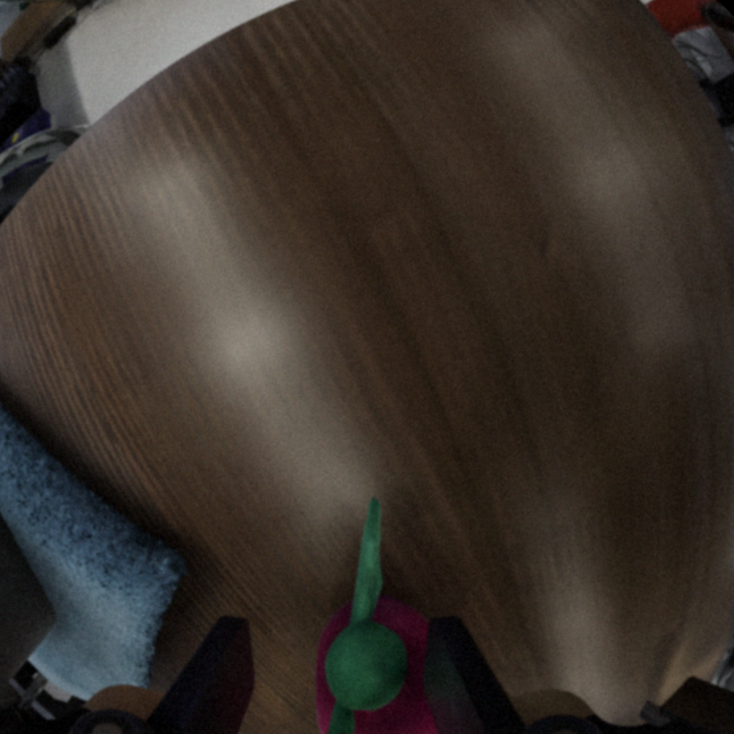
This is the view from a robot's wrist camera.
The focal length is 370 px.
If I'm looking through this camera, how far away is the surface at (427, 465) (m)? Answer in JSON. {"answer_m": 0.105}
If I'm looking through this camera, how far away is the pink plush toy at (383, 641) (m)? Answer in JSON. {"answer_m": 0.055}
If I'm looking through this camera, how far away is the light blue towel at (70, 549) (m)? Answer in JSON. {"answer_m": 0.082}
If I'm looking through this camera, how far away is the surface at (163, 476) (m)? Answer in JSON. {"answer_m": 0.108}
